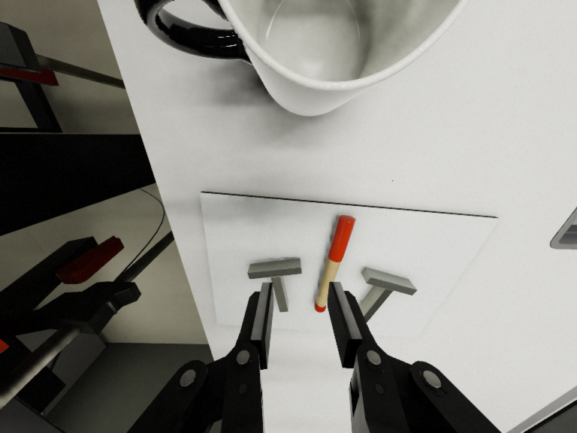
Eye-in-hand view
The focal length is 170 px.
Operator: is pixel (26, 180) further away than 100 millimeters from cam
Reply YES or NO.
Robot: YES
Operator: is pixel (102, 283) further away than 100 millimeters from cam
Reply YES or NO.
Robot: YES
Operator: is pixel (219, 323) further away than 150 millimeters from cam
Reply YES or NO.
Robot: YES
Operator: is pixel (16, 305) further away than 110 millimeters from cam
Reply YES or NO.
Robot: YES
